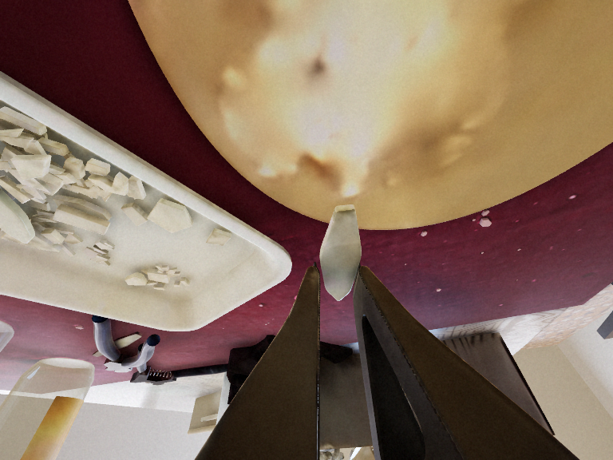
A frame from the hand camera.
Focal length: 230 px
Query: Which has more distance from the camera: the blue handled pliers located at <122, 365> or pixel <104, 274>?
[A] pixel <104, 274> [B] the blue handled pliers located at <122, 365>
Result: [B] the blue handled pliers located at <122, 365>
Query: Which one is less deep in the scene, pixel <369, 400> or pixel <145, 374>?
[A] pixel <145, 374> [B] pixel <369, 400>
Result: [B] pixel <369, 400>
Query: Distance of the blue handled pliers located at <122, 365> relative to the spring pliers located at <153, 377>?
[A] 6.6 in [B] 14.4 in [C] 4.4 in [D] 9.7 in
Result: [C] 4.4 in
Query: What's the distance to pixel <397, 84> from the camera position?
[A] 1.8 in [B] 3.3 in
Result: [B] 3.3 in
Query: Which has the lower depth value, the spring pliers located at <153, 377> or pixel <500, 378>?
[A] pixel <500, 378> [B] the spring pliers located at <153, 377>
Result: [A] pixel <500, 378>
